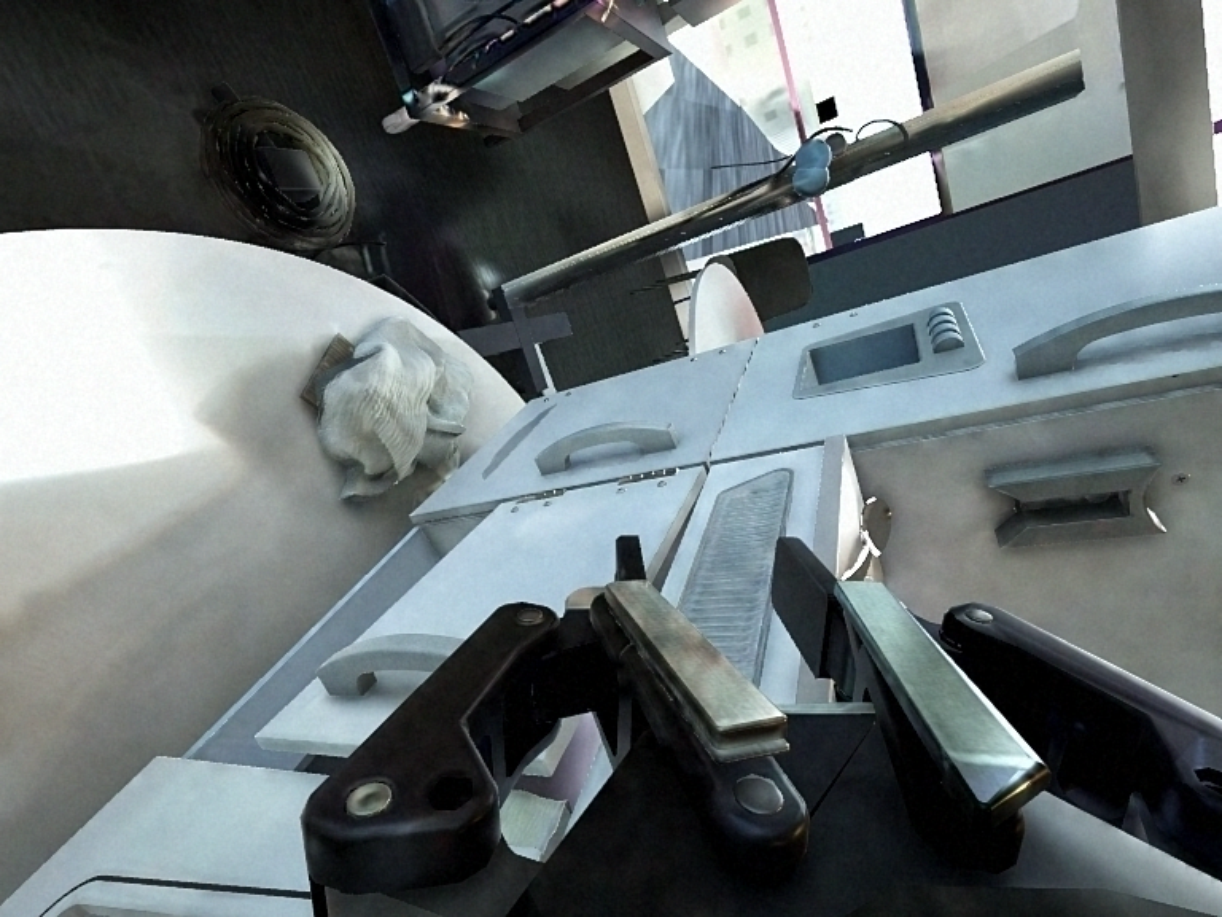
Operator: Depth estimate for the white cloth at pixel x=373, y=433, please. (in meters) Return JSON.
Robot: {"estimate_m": 0.556}
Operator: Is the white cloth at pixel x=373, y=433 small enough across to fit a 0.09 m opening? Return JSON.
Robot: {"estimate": false}
